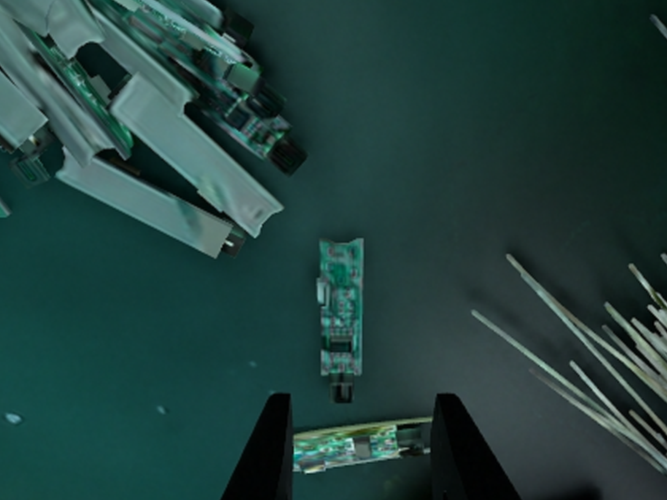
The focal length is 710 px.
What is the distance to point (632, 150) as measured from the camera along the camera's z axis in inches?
5.17

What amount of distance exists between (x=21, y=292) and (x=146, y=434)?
0.138 ft

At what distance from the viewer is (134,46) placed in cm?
11.6

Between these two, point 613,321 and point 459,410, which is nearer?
point 459,410

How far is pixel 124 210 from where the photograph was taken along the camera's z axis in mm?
134

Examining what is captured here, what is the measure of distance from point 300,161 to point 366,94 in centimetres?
1.7

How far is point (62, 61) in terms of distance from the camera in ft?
0.39

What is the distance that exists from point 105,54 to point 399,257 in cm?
6.6

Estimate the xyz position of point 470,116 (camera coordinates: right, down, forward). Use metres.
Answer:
(0.025, -0.024, 0.129)

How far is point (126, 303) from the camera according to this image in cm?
14.5

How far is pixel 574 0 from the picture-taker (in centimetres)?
12.0

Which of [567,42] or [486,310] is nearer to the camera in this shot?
[567,42]

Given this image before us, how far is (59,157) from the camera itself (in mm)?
132

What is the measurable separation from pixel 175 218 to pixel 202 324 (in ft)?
0.09

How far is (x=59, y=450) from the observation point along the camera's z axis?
0.16m

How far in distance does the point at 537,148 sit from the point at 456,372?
5.1 centimetres

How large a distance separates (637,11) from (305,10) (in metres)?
0.06

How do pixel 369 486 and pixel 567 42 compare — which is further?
pixel 369 486

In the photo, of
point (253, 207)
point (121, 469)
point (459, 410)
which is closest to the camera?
point (459, 410)

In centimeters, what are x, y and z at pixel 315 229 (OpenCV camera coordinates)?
(-0.4, -0.4, 13.8)

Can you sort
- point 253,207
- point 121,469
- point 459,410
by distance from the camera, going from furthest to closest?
point 121,469, point 253,207, point 459,410

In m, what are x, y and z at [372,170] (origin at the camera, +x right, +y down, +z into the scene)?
(0.007, -0.015, 0.133)

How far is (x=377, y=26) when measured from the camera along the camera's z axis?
0.12 meters
